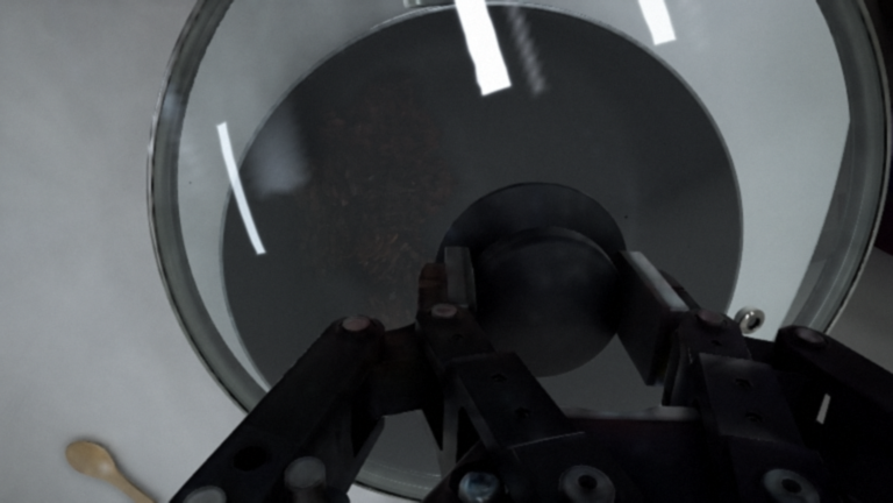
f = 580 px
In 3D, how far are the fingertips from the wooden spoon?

around 41.9 cm

